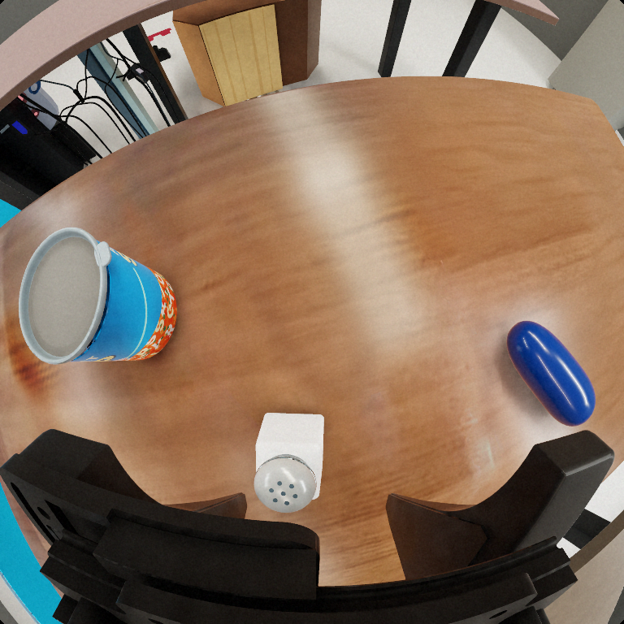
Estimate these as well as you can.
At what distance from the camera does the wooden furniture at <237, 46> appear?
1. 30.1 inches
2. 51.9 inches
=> 1. 30.1 inches
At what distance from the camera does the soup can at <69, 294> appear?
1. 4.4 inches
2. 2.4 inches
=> 1. 4.4 inches
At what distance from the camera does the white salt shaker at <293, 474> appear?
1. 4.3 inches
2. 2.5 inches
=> 1. 4.3 inches
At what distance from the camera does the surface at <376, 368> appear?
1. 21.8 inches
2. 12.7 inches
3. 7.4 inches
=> 3. 7.4 inches
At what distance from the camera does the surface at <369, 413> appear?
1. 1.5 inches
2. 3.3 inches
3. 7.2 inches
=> 3. 7.2 inches
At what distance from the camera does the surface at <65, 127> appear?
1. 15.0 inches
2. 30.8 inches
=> 2. 30.8 inches
